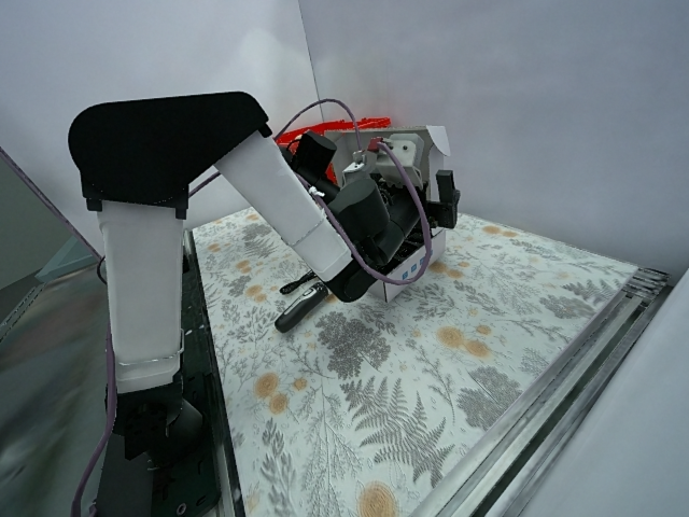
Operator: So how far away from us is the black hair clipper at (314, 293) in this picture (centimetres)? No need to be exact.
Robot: 49 cm
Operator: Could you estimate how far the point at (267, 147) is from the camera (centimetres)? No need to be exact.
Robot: 21 cm
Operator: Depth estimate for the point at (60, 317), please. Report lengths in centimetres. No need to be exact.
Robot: 67 cm
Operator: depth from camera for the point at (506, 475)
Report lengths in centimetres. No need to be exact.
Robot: 31 cm
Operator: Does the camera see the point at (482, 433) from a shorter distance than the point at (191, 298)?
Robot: Yes
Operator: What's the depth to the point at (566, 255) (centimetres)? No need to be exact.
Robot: 50 cm
